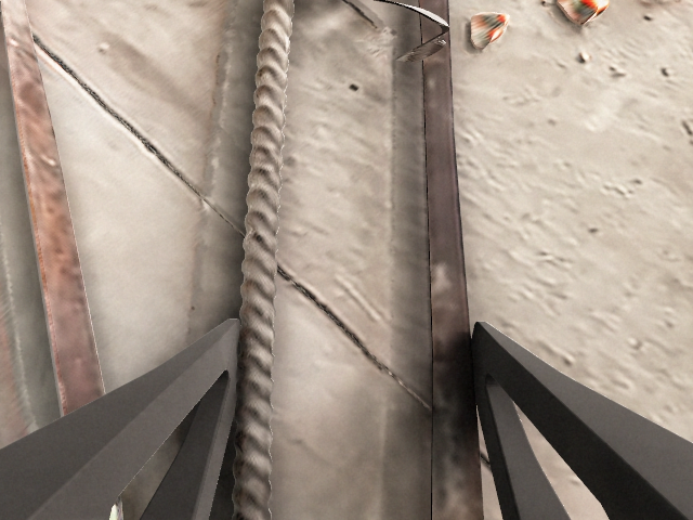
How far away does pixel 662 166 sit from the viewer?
0.423 ft

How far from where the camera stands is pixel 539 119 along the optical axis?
0.13 m

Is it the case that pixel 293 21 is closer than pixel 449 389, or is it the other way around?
pixel 449 389

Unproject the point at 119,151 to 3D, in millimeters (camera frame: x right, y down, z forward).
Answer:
(-78, -37, 134)

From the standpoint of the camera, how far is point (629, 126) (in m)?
0.13

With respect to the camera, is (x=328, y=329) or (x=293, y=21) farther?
(x=293, y=21)

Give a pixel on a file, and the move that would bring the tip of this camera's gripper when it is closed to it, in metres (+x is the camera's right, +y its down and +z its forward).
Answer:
(81,379), offset (-0.078, 0.011, -0.006)

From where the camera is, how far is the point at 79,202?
131 mm

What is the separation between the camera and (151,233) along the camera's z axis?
12.8cm

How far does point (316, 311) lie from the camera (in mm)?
123

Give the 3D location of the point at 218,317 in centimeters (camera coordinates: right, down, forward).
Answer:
(-4.0, 1.8, 12.3)

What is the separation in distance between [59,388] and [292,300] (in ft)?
0.22

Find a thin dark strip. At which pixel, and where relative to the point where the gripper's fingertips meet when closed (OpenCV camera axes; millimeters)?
(427, 49), offset (23, -89, 7)

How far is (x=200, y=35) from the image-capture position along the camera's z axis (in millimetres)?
141

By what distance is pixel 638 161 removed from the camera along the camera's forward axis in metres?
0.13

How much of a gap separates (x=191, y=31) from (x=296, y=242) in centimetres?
8.8

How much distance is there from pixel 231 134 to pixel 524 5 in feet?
0.38

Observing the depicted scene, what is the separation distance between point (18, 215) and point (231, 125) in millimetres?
76

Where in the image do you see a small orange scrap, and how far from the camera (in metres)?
(482, 26), 0.135 metres
